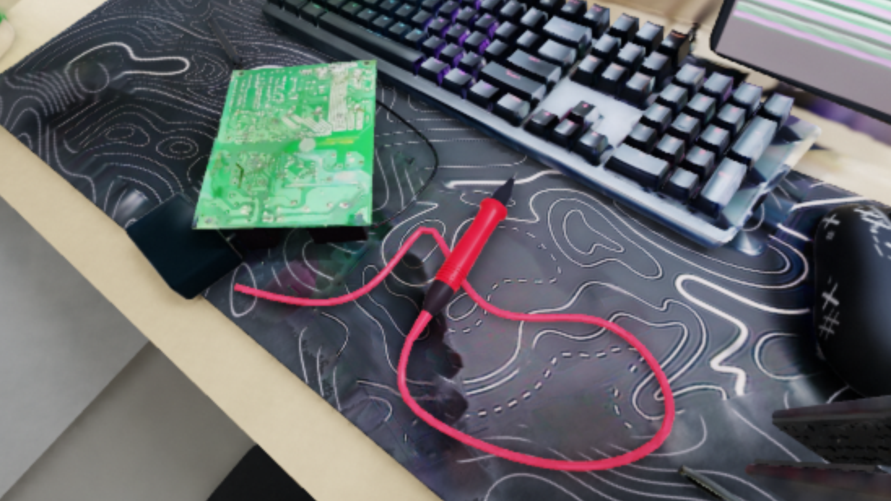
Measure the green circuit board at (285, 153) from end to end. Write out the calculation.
Physical span ≈ 11.1 cm
Edge pixels: (211, 152), (372, 156)
Apparent span = sqrt((372 - 211)^2 + (156 - 152)^2) = 161 px
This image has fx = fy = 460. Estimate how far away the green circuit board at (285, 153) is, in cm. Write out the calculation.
Depth = focal length * physical span / apparent span = 460 * 11.1 / 161 = 31.7 cm
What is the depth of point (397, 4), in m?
0.402
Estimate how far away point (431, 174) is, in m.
0.340
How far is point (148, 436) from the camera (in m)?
1.081
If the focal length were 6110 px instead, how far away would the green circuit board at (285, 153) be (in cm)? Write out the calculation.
Depth = focal length * physical span / apparent span = 6110 * 11.1 / 161 = 421.2 cm
